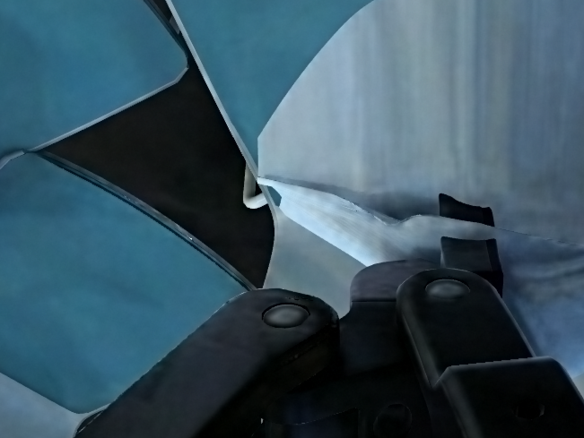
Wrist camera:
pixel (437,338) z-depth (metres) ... 0.115
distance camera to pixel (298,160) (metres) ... 0.184
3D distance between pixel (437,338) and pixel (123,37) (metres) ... 1.099
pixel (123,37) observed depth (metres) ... 1.176
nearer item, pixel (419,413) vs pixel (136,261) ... pixel (419,413)
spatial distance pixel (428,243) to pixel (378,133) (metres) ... 0.028
